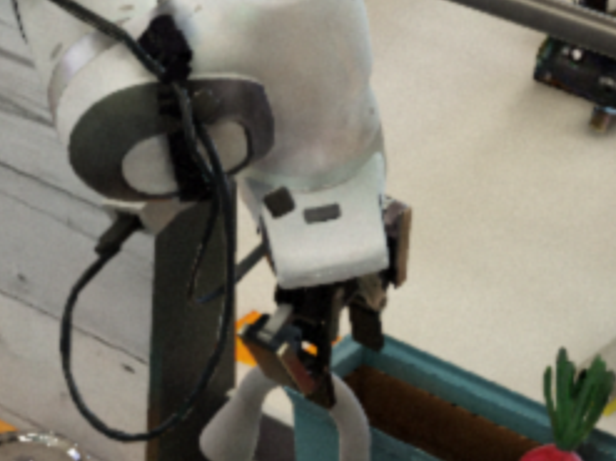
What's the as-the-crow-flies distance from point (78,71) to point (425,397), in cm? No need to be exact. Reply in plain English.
roughly 49 centimetres
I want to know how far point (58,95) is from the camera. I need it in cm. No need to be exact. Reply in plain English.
Looks like 130 centimetres.
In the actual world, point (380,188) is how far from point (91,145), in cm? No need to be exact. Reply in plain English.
They're about 18 centimetres apart.
